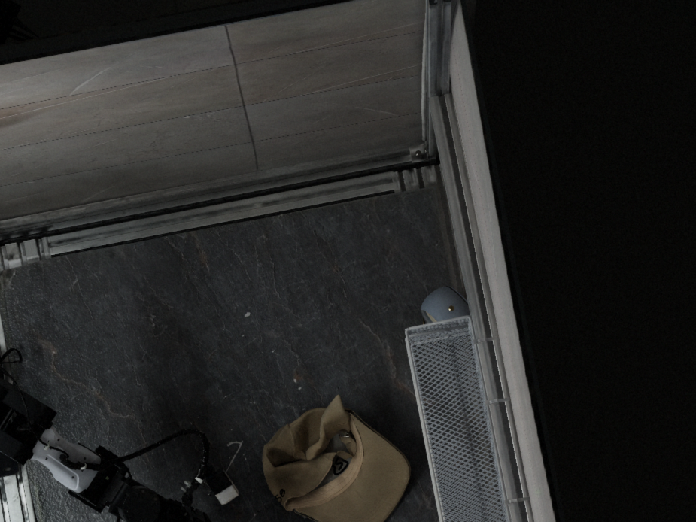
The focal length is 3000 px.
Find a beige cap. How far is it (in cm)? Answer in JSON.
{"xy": [320, 490], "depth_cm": 471.8}
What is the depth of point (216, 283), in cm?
478.5
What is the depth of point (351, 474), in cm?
472.3
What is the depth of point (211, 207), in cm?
481.7
